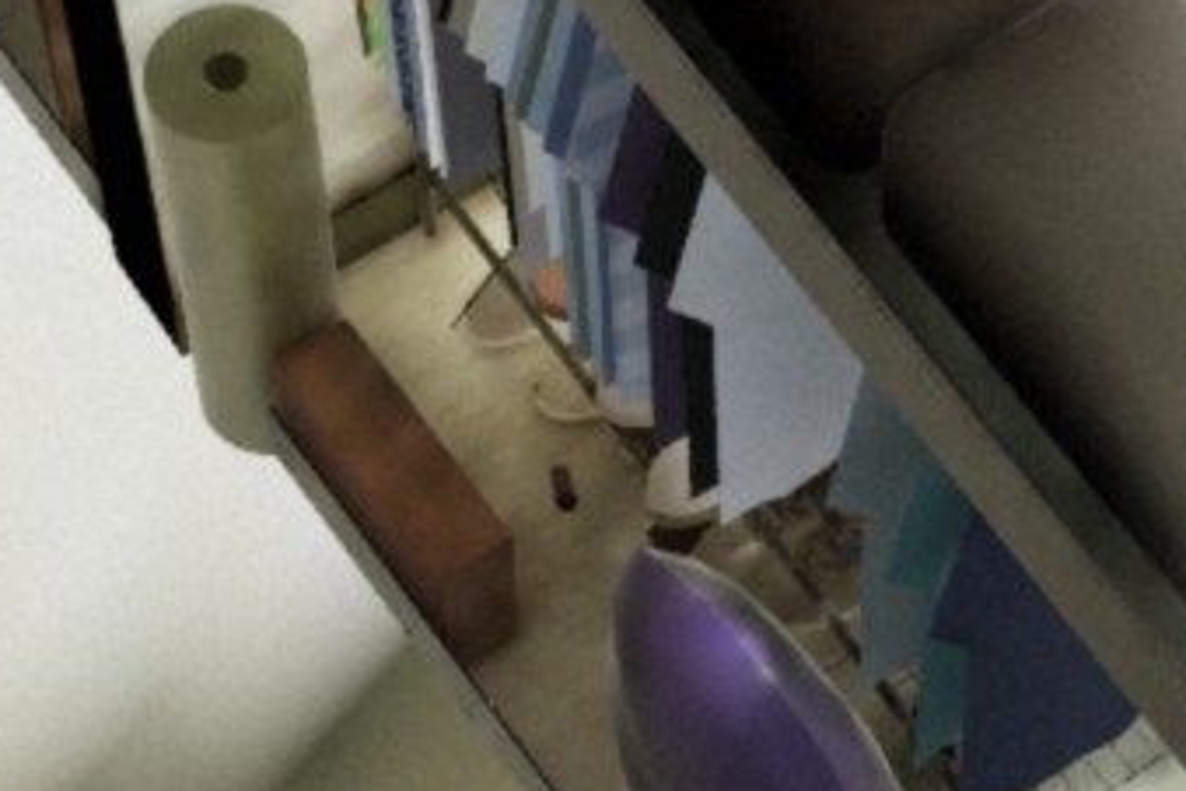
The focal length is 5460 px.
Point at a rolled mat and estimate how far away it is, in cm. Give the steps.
Pixel: (218, 187)
Edges: (171, 242), (328, 213)
Size in the image = sqrt((328 - 171)^2 + (242 - 213)^2) = 160 px
Real size ≈ 14.0 cm
Depth = focal length * real size / size in the image = 5460 * 14.0 / 160 = 477.8 cm
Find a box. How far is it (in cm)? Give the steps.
Pixel: (397, 474)
Edges: (299, 346), (515, 636)
Size in the image = sqrt((515 - 299)^2 + (636 - 346)^2) = 362 px
Real size ≈ 34.0 cm
Depth = focal length * real size / size in the image = 5460 * 34.0 / 362 = 512.8 cm
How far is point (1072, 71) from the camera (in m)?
3.216
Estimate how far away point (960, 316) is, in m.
3.254
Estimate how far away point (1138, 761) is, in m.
5.027
